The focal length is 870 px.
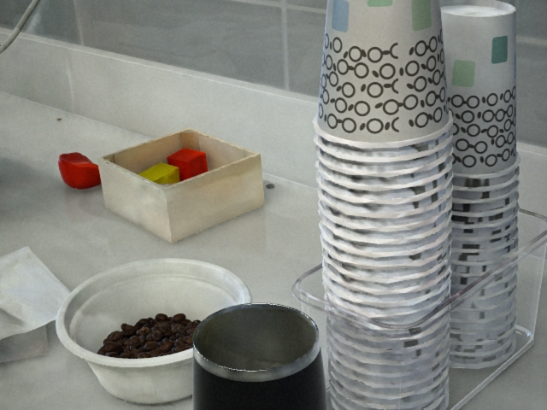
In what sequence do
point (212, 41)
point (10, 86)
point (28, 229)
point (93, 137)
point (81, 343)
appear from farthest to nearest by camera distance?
point (10, 86), point (93, 137), point (212, 41), point (28, 229), point (81, 343)

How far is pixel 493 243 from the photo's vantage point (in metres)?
0.647

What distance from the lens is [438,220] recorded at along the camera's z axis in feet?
1.843

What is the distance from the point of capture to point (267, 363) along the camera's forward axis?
0.599 m

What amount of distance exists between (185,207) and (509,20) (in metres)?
0.428

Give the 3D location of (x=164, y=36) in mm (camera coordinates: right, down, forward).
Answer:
(-144, -223, 1151)

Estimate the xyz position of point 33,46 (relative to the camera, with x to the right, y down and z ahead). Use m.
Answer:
(-0.369, -0.244, 1.342)

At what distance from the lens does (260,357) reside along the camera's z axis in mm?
597

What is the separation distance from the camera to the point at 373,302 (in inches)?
22.51

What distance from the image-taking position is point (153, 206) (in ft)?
3.015

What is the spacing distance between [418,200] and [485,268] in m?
0.140

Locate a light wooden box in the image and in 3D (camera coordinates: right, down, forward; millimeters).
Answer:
[186, 218], at (-92, 14, 920)

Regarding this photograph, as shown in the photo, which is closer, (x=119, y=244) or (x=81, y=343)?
(x=81, y=343)

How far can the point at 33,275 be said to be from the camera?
2.666 feet

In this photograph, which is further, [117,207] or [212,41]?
[212,41]

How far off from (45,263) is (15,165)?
0.984ft

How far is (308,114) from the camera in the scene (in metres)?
0.997

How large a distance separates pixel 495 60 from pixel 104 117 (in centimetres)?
78.9
